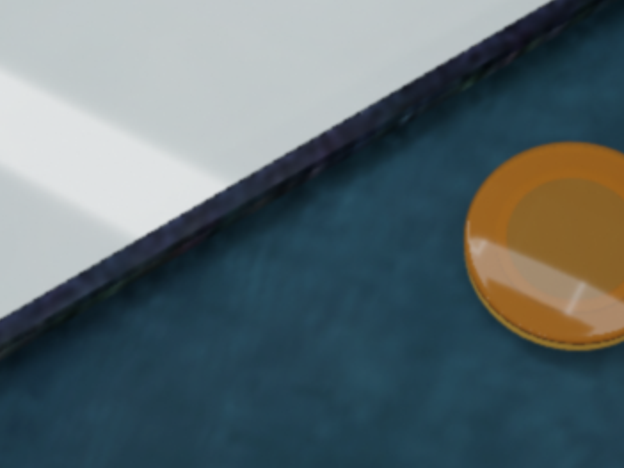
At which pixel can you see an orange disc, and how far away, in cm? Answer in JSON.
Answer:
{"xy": [536, 250], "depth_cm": 13.7}

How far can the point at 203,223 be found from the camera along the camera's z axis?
0.493 ft

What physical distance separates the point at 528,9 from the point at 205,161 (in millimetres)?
56

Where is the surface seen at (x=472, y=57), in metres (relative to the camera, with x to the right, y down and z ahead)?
(0.025, -0.028, 0.153)

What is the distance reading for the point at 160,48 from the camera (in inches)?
6.44

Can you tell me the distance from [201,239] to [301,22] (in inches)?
1.56

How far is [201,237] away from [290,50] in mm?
34

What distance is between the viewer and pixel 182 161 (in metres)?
0.15

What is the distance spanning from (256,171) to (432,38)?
35mm

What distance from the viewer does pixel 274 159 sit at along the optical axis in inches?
5.99

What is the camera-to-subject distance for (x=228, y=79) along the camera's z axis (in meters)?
0.16

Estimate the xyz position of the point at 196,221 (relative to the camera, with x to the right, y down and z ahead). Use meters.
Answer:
(-0.017, -0.002, 0.150)

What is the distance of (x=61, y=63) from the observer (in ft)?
0.54

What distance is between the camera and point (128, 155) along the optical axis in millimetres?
157

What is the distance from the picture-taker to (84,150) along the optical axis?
158mm
